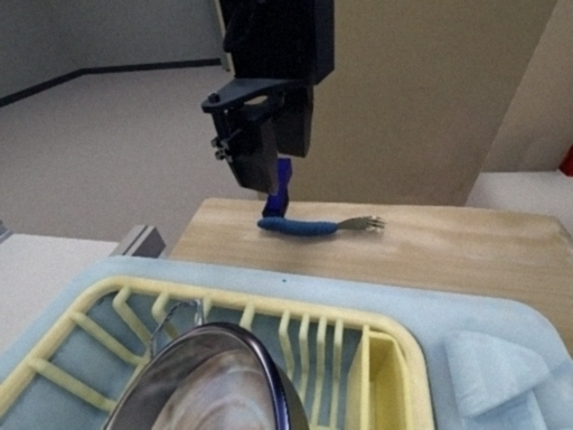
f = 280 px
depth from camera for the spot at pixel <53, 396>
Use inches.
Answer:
Roughly 5.6 inches.
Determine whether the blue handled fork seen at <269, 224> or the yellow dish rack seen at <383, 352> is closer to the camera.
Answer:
The nearer one is the yellow dish rack.
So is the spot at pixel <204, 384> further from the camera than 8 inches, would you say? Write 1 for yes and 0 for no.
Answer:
0
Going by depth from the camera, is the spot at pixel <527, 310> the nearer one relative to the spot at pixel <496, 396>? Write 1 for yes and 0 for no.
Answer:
0
